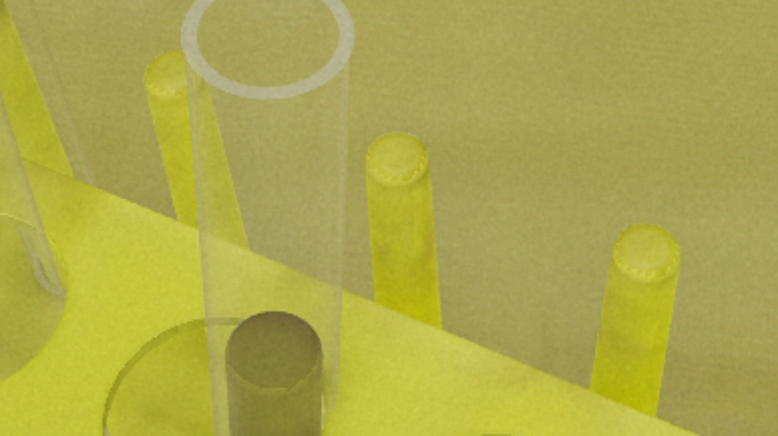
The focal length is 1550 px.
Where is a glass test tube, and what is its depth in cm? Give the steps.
Location: (276, 274)
Edges: (201, 249), (343, 237)
Span in pixels = √((343 - 201)² + (249 - 237)²) = 143 px
Actual span ≈ 1.2 cm
Distance from the camera = focal length · actual span / span in pixels = 1550 · 1.2 / 143 = 13.0 cm
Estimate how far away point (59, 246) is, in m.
0.173
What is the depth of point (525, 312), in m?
0.266
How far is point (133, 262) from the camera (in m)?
0.171
